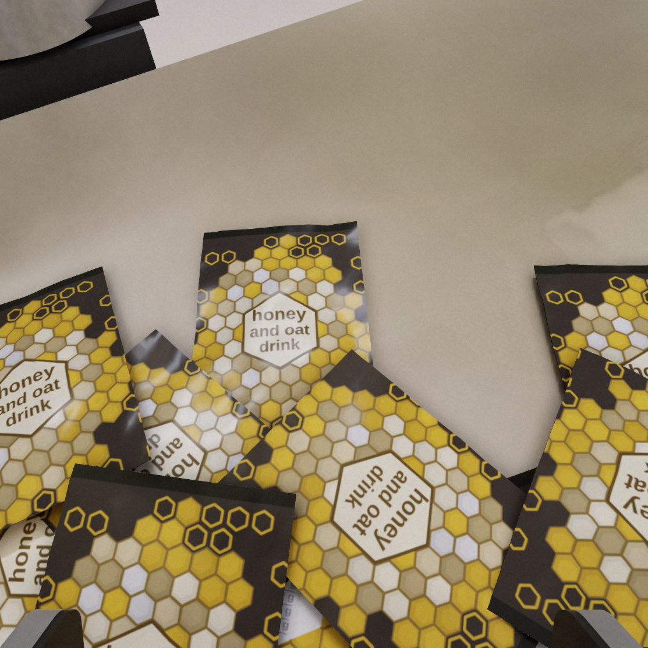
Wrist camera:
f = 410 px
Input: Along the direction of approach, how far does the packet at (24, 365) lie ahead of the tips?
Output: About 9 cm
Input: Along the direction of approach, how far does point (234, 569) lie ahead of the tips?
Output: About 4 cm
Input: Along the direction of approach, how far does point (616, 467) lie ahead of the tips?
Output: About 6 cm
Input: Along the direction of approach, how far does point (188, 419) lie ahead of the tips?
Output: About 8 cm
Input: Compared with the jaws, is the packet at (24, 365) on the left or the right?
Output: Left
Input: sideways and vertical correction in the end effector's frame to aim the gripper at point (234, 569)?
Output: Left 2 cm / down 2 cm
